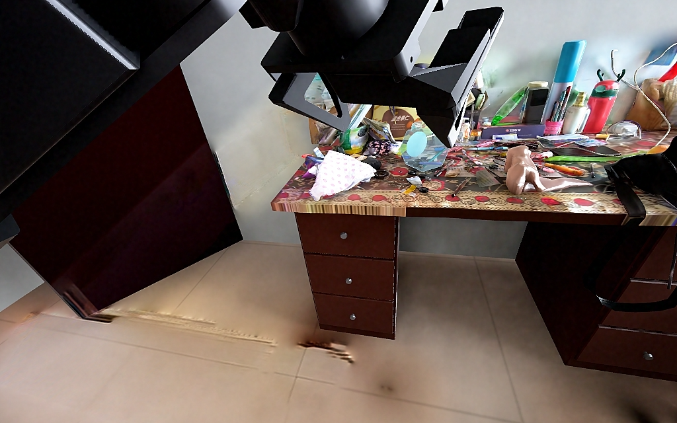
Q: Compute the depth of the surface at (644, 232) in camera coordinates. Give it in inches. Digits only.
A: 27.7
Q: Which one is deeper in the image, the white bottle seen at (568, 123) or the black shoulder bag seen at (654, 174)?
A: white bottle
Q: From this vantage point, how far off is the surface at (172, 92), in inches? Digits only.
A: 53.1
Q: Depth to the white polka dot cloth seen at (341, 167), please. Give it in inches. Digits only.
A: 32.0
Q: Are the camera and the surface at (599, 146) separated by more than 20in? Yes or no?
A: yes
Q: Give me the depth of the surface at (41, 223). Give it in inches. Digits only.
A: 47.4
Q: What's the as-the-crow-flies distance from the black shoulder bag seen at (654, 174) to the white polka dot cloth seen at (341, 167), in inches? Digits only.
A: 30.6
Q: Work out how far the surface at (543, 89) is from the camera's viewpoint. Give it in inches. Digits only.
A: 37.5
